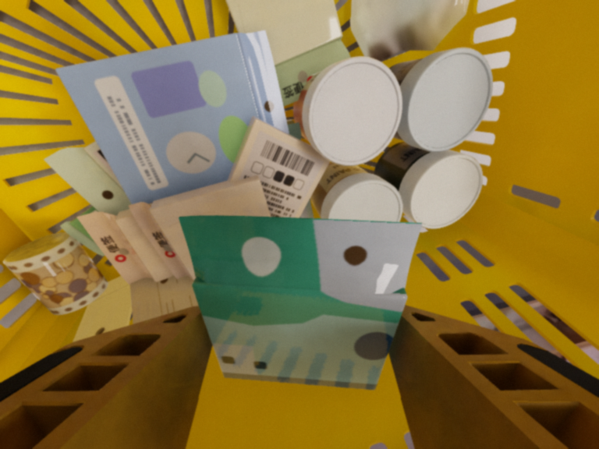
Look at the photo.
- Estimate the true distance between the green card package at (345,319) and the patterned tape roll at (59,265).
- 201 mm.
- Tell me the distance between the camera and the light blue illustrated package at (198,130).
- 144 mm.
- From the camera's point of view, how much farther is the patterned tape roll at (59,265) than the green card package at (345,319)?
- 94 mm.
